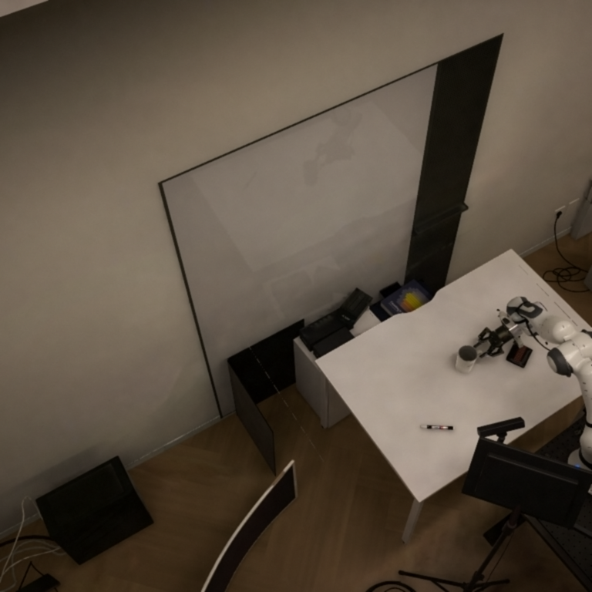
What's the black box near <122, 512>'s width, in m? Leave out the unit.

0.42

